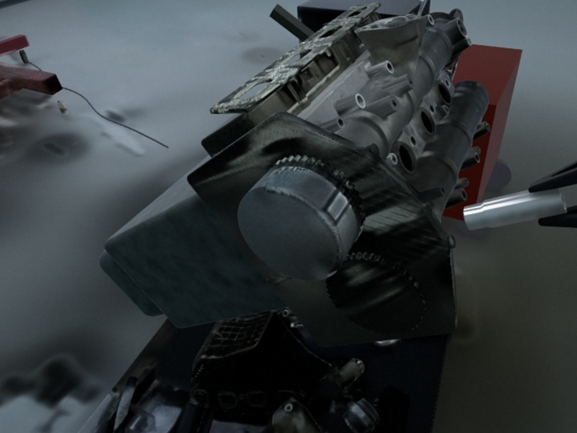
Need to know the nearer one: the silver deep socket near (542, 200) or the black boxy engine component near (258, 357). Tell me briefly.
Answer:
Closer: the silver deep socket
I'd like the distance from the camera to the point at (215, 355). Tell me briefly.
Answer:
About 1039 mm from the camera.
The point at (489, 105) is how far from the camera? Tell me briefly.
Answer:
Looks like 1165 mm.
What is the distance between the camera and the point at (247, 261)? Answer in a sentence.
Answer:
It's 495 mm away.
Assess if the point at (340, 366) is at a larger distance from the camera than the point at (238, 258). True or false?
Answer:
True.
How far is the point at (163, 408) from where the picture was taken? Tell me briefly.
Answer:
Depth: 1028 mm.
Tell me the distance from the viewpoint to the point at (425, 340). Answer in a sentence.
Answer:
It's 1107 mm away.
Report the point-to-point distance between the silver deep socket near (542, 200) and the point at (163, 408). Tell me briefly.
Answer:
Close to 950 mm.
